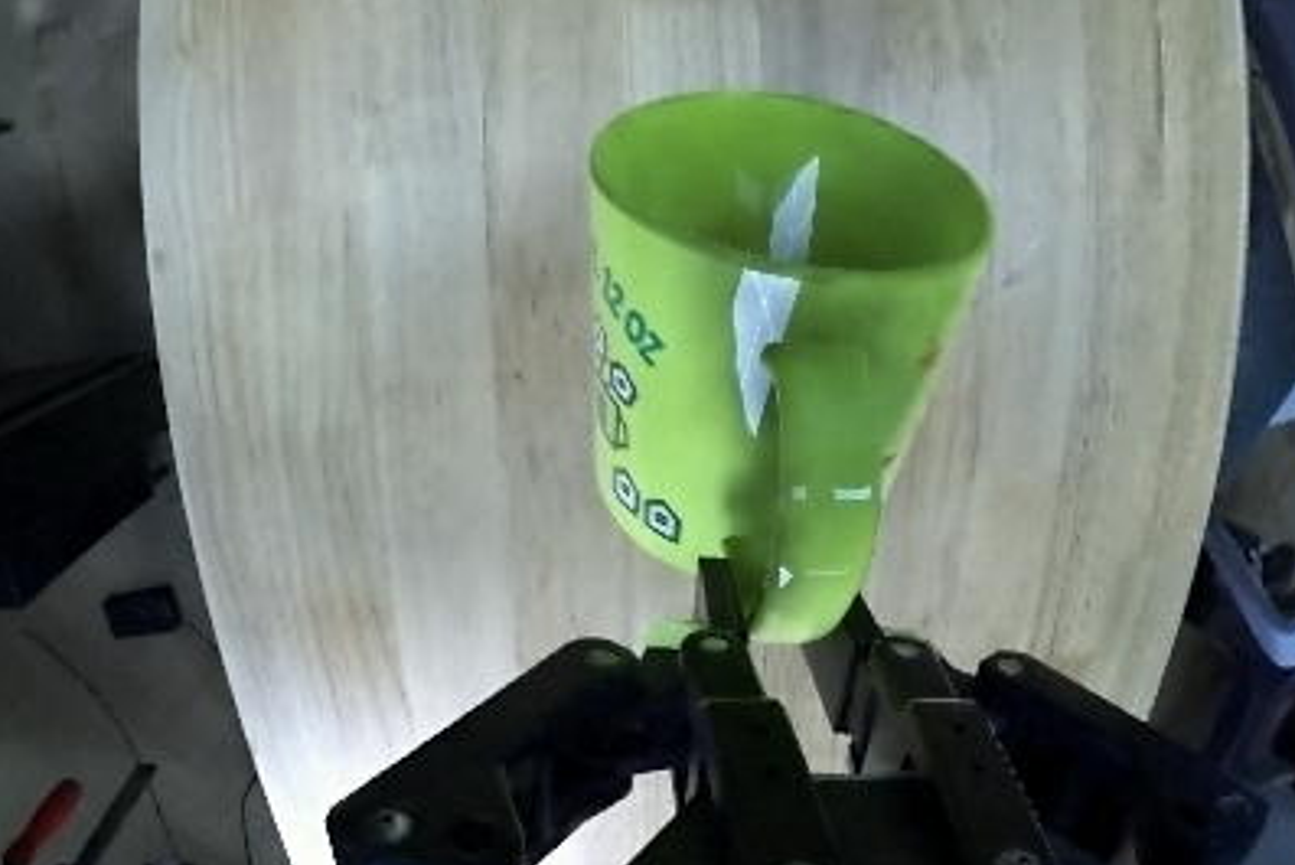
Side to side, the width of the lime-green mug is about 7.5 centimeters.
